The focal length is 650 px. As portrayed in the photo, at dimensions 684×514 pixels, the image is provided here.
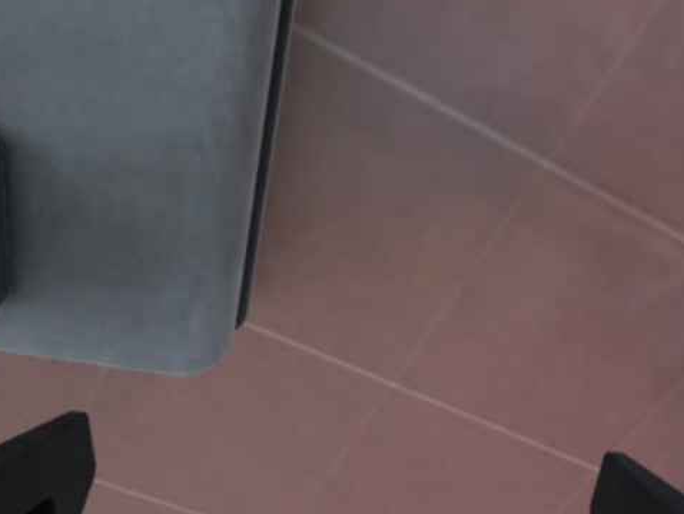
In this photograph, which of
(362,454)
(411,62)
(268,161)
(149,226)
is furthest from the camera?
(362,454)

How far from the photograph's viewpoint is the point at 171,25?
386 millimetres

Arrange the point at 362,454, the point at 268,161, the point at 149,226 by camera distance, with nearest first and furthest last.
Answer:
1. the point at 149,226
2. the point at 268,161
3. the point at 362,454

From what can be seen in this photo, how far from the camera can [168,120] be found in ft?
1.353

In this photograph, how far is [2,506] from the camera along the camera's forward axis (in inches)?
3.47

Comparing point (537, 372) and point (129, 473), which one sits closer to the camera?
point (537, 372)

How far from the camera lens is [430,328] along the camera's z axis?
0.714 metres

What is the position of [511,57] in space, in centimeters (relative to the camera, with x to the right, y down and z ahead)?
(15.2, -17.8, 58.0)

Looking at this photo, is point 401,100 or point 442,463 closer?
point 401,100

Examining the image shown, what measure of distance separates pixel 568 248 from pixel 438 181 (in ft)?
0.523

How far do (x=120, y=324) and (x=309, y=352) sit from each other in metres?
0.282

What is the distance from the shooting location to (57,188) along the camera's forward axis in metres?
0.433

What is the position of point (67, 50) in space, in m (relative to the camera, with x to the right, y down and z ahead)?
(-0.164, -0.124, 0.392)

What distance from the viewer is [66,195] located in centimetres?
43.5

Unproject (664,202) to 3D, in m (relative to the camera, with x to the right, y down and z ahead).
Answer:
(0.323, -0.054, 0.647)

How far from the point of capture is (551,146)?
2.029 feet

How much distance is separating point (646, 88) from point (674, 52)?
3.7cm

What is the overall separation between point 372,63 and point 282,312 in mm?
279

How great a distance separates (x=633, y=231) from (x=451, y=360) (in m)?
0.237

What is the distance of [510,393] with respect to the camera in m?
0.758

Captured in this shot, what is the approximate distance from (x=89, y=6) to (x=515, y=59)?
0.364 meters

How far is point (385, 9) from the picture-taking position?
560 millimetres

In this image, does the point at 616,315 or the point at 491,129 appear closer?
the point at 491,129
